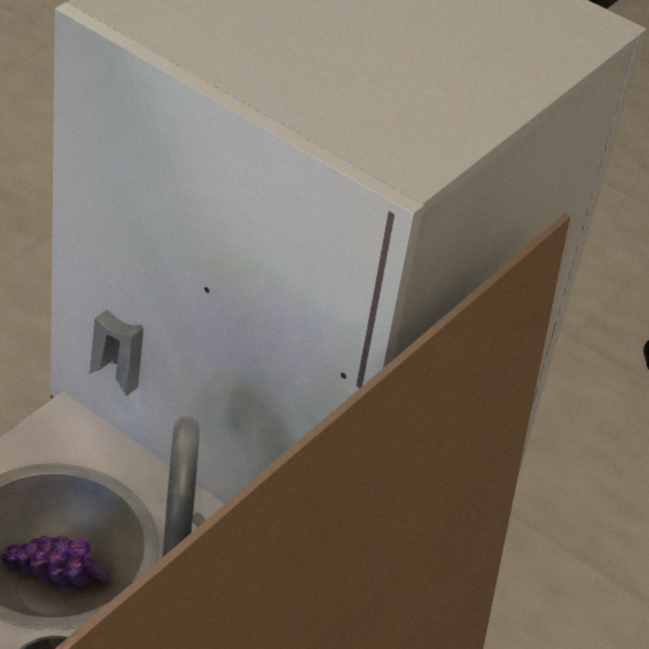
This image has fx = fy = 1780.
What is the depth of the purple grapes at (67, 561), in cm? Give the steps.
Physical span: about 7.4 cm
Edge pixels: (21, 543), (108, 578)
Span in pixels = sqrt((108 - 21)^2 + (578 - 543)^2) = 94 px
Depth = focal length * physical span / span in pixels = 1780 * 7.4 / 94 = 140.1 cm
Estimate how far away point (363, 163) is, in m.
1.14
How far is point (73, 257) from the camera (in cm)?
137.6
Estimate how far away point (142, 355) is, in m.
1.38
